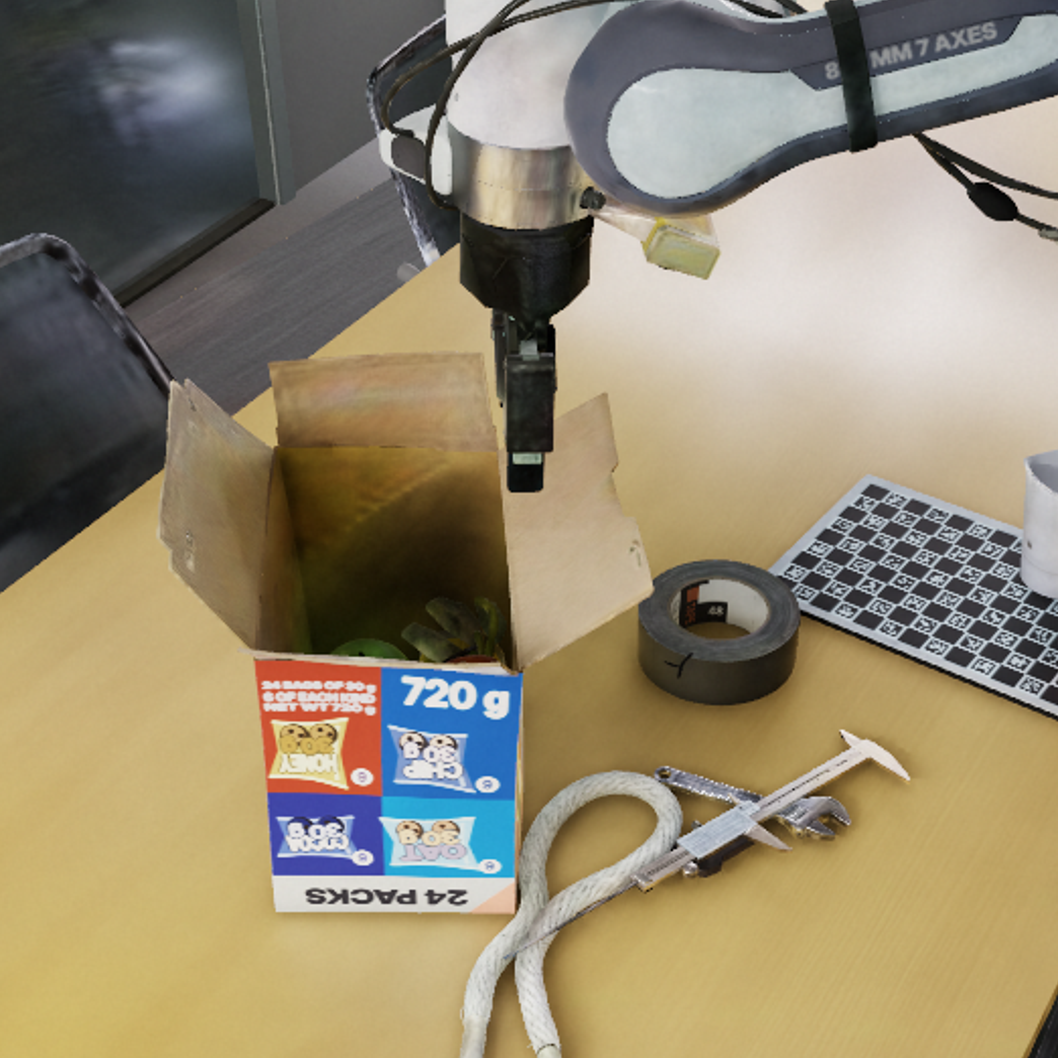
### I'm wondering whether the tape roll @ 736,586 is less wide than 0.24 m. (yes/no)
Yes.

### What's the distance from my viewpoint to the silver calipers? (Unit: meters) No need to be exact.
1.3 m.

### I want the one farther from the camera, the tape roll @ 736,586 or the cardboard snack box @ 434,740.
The tape roll.

